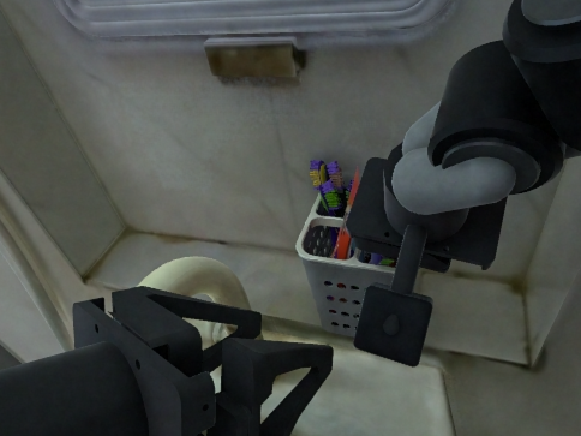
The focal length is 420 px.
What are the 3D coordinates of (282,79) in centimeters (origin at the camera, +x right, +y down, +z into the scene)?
(-0.7, -13.2, 40.6)

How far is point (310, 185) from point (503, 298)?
0.26 m

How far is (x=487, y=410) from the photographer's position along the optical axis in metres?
0.48

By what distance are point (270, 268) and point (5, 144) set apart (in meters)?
0.34

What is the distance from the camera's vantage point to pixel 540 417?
1.488 ft

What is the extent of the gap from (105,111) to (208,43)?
192 millimetres

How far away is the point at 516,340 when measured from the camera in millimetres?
426

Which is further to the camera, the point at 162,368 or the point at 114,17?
the point at 114,17

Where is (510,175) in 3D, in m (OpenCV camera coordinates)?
(0.095, -0.018, 0.177)

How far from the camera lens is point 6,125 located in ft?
1.57

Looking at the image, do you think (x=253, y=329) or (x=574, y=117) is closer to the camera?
(x=574, y=117)

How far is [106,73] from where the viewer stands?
0.47 metres

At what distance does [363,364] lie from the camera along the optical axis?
18.30 inches

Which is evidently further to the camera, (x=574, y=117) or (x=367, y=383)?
(x=367, y=383)

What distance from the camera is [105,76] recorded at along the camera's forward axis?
47.8cm

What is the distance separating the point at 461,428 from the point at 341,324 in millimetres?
247

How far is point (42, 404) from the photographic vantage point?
138 millimetres
